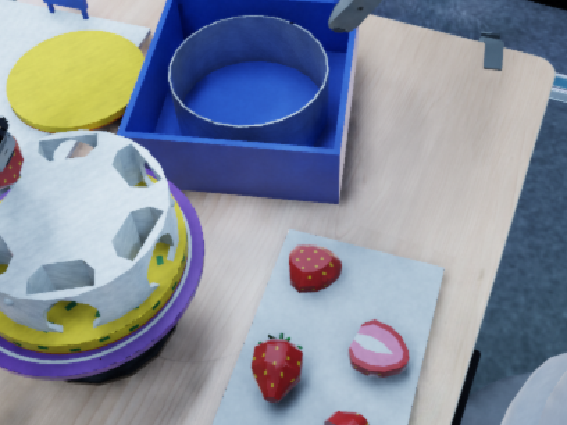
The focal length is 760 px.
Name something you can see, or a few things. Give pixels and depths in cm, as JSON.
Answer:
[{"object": "strawberry", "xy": [380, 359], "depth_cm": 56.9}, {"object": "cake stand", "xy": [143, 345], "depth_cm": 52.1}, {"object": "cake ring", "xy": [242, 34], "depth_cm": 76.1}]

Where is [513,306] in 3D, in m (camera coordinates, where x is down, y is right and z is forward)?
(0.159, 0.392, 1.299)

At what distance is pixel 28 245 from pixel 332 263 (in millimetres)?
239

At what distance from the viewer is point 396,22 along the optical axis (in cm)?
82.7

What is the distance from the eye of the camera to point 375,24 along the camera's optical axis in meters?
0.827

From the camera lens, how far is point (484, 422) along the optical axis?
0.860 m

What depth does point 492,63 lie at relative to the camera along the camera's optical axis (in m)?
0.780

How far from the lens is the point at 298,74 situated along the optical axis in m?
0.778

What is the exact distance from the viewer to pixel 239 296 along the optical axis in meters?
0.636

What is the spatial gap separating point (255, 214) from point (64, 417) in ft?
0.749

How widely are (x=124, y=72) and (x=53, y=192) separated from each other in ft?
0.891

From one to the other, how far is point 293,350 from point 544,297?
0.865 meters

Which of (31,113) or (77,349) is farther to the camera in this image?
(31,113)

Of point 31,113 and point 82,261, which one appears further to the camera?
point 31,113

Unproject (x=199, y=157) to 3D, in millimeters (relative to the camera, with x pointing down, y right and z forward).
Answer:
(-48, -73, 659)

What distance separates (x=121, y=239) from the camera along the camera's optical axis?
1.691 feet

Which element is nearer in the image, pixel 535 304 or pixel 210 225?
pixel 210 225

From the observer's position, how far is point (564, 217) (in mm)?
1401
